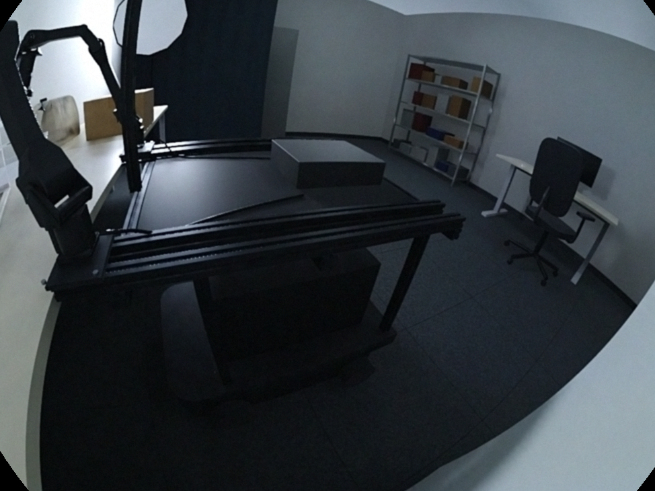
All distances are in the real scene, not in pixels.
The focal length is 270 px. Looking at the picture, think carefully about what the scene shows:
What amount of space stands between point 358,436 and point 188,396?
59.8 cm

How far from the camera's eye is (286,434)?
78.6 centimetres

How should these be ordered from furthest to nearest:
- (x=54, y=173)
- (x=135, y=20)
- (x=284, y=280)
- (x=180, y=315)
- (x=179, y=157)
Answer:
(x=180, y=315)
(x=179, y=157)
(x=284, y=280)
(x=135, y=20)
(x=54, y=173)

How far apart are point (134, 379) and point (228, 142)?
1.003 meters

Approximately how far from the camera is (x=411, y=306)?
1.423 meters

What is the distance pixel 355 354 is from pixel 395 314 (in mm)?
192

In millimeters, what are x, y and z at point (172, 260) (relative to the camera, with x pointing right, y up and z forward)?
(-217, -22, 337)

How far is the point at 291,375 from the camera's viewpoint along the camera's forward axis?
0.755m

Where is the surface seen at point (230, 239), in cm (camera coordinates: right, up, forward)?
(-15.9, 0.9, 42.6)

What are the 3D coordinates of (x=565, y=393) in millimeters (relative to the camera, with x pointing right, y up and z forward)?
(442, -281, 312)

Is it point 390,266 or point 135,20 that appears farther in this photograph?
point 390,266

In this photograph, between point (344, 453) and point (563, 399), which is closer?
point (563, 399)

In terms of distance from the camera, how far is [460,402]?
3.084 feet

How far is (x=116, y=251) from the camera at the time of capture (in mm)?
332

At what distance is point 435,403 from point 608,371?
2.930 ft

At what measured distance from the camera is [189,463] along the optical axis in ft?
2.007

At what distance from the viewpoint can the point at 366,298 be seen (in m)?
0.879

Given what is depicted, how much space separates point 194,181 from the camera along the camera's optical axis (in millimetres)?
607

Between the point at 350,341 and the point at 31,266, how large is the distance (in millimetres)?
903

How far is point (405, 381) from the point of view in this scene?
1.029m

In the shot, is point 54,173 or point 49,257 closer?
point 54,173

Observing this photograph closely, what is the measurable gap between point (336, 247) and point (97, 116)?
132.5cm

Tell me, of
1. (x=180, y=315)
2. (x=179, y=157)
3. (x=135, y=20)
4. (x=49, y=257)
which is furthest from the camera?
(x=180, y=315)
